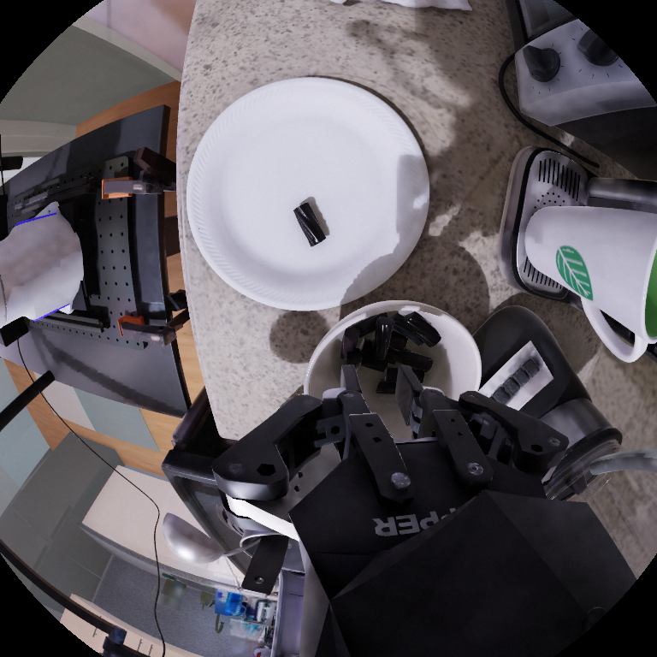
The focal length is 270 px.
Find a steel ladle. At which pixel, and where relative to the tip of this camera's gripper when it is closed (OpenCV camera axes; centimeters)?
(179, 534), offset (-13.9, 12.0, -2.6)

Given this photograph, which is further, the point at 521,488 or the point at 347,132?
the point at 347,132

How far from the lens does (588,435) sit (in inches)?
8.10

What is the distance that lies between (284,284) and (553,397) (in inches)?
11.17

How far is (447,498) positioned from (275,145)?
0.274 meters

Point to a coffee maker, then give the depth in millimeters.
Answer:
[518,163], 193 millimeters

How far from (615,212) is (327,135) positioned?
9.53 inches

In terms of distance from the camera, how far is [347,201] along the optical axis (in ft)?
0.755

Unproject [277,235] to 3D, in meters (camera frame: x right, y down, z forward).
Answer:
(-0.048, -0.088, 0.246)

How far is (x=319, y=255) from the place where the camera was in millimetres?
253

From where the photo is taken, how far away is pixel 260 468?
7.3 cm

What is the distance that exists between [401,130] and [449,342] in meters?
0.198

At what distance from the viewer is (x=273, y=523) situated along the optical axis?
0.066 metres

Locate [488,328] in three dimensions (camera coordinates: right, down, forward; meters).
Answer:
(0.170, 0.000, 0.257)

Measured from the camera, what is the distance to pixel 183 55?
0.435m

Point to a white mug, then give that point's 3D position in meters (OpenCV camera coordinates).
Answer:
(604, 275), at (0.178, -0.034, 0.110)

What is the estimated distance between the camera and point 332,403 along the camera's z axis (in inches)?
4.93

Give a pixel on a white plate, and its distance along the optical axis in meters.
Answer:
(239, 206), 0.234 meters

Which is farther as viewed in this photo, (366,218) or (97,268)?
(97,268)

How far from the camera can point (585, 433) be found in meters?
0.153

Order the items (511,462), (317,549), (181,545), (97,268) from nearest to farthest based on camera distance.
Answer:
(317,549)
(511,462)
(181,545)
(97,268)
